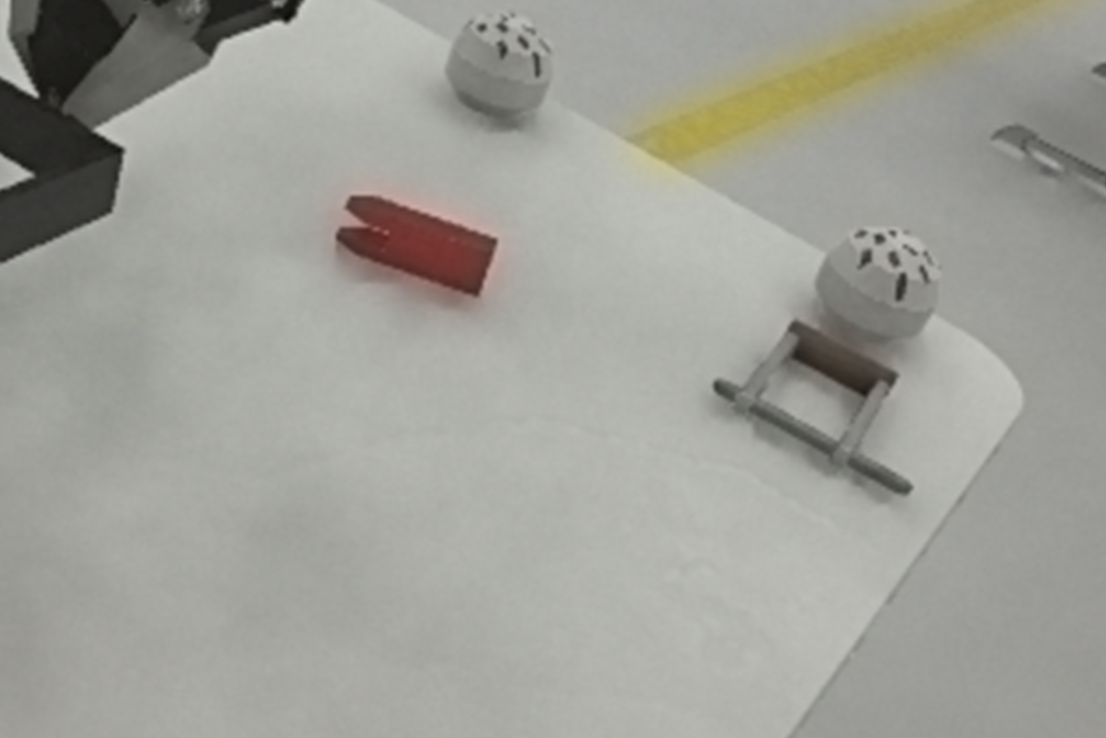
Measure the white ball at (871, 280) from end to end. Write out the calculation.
Physical span ≈ 4.7 cm
Edge pixels: (826, 258), (934, 312)
Span in the image = √((934 - 826)² + (312 - 258)²) = 121 px
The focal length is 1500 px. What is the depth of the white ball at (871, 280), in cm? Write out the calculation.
Distance from the camera = focal length × physical span / span in the image = 1500 × 4.7 / 121 = 58.3 cm
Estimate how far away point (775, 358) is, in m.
0.550
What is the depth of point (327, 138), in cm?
61.2
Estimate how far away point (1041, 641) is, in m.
1.621
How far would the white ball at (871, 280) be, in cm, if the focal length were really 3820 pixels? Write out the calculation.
Distance from the camera = focal length × physical span / span in the image = 3820 × 4.7 / 121 = 148.4 cm
